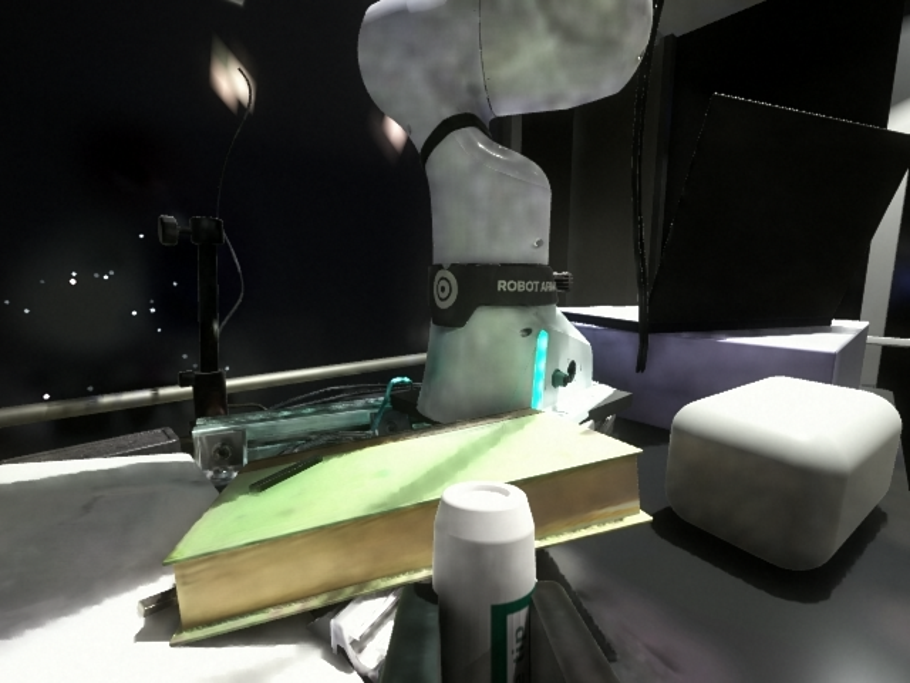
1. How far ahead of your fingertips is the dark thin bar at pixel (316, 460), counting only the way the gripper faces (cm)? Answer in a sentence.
Along the gripper's pointing direction, the dark thin bar at pixel (316, 460) lies ahead of the fingertips by 19.1 cm.
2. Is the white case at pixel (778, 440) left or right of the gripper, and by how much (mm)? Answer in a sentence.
The lateral move that lines the hand up with the white case at pixel (778, 440) is 197 mm right.
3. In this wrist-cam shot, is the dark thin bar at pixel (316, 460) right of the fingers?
no
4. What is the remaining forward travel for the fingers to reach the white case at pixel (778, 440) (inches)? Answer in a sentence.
The fingertips would draw level with the white case at pixel (778, 440) after a forward move of 7.4 in.
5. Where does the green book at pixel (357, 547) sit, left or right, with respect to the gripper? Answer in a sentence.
Aligning the TCP with the green book at pixel (357, 547) requires a shift to the left.
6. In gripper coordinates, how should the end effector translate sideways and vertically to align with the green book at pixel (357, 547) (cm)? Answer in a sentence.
The sideways and vertical offset from the gripper's axis to the green book at pixel (357, 547) is 4.7 cm left and 2.1 cm down.
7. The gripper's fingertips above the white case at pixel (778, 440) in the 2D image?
No.
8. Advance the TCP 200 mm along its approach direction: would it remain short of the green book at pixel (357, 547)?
no
